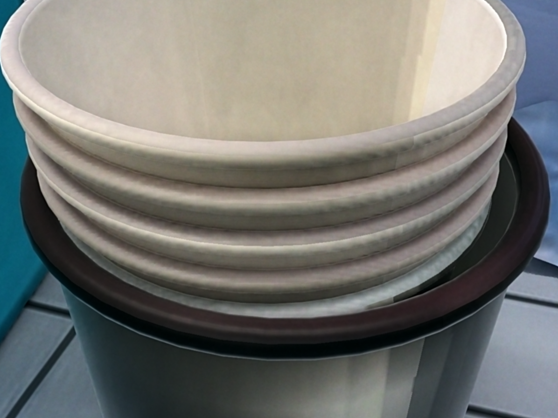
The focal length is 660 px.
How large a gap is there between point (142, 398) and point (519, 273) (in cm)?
5.8

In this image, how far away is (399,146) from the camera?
69 mm

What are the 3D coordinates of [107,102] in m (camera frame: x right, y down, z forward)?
(-0.031, -0.019, 0.118)

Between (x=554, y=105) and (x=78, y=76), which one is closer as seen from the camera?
(x=78, y=76)

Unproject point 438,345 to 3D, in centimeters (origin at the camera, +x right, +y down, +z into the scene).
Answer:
(2.2, 1.9, 9.1)

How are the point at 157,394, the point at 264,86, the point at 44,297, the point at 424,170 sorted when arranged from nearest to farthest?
the point at 424,170 → the point at 157,394 → the point at 264,86 → the point at 44,297

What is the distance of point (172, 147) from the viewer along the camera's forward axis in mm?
67

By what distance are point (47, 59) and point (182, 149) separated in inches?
1.72

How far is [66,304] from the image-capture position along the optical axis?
213 millimetres

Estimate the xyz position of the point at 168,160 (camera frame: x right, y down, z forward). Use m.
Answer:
(-0.011, -0.005, 0.068)

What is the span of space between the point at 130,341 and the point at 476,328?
0.050m

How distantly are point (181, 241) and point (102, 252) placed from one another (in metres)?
0.014

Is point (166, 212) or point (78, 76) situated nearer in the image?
point (166, 212)

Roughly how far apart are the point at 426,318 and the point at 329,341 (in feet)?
0.042

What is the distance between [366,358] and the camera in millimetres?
85

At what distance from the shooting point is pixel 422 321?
0.081 meters

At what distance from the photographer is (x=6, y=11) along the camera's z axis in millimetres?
178

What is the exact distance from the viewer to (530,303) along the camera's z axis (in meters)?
0.213

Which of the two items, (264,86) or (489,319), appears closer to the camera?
(489,319)

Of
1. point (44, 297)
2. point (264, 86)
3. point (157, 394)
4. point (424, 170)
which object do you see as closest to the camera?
point (424, 170)

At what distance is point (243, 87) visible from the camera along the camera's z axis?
13.6 cm

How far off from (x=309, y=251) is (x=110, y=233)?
0.089ft

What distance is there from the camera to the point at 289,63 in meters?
0.134
